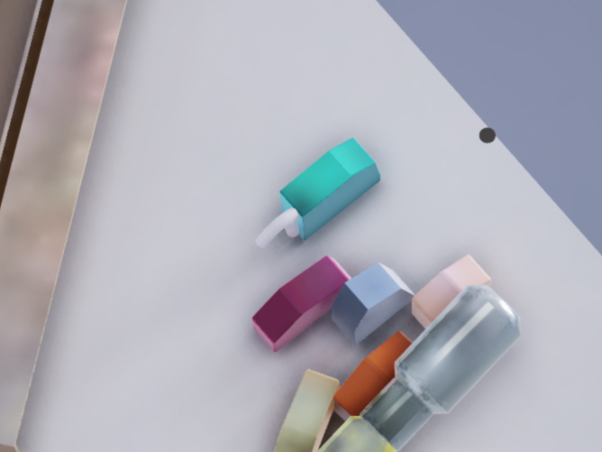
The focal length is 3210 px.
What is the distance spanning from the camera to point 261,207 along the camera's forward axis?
1.002 metres

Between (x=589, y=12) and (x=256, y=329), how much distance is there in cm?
85.4

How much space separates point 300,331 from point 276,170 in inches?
2.12

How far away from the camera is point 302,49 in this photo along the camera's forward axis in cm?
101.8

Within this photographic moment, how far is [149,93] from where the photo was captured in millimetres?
1015

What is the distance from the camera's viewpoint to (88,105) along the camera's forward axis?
3.237ft

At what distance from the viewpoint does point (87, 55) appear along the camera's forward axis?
39.05 inches

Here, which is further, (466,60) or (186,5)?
(466,60)

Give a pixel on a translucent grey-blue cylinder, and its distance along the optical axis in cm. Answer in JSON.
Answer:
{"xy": [418, 382], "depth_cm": 94.4}

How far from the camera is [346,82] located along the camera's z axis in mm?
1014

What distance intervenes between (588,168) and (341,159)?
2.661 ft

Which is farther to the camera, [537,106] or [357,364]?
[537,106]

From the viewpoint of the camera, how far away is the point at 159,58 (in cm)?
101.9

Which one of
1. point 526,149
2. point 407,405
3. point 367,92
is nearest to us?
point 407,405

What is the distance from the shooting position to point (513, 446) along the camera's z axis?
38.39 inches

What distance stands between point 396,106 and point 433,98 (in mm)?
12

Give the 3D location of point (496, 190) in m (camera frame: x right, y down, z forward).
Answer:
(0.061, -0.011, 1.001)

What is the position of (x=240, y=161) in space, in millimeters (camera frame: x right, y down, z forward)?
(-19, -20, 1007)
